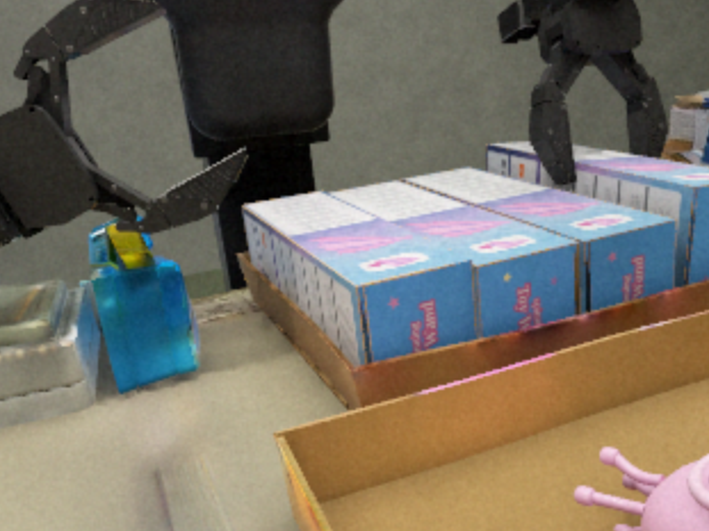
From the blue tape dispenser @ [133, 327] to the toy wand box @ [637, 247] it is 39.2cm.
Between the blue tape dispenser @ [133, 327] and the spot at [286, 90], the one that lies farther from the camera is the spot at [286, 90].
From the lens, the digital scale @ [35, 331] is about 58.7cm away.
